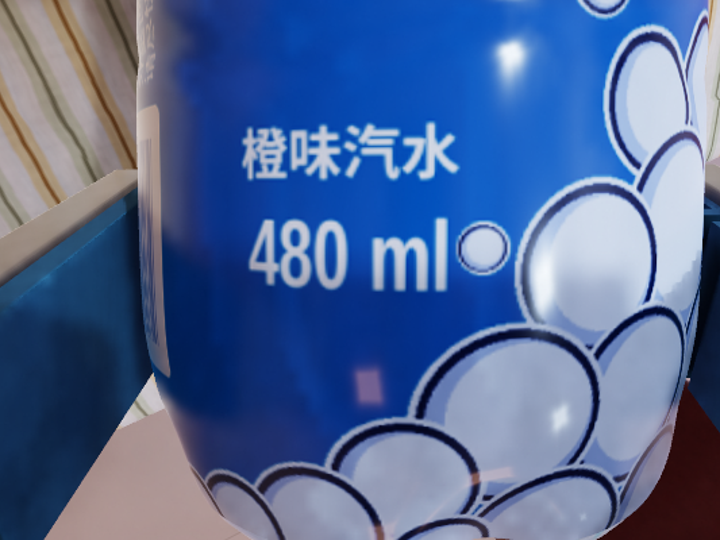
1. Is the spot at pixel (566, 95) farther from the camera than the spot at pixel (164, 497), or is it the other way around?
spot at pixel (164, 497)
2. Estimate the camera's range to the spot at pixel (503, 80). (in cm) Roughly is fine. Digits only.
4
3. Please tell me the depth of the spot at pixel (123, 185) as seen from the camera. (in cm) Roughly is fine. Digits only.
7
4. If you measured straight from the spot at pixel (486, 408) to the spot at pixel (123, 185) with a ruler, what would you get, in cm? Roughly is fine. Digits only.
6
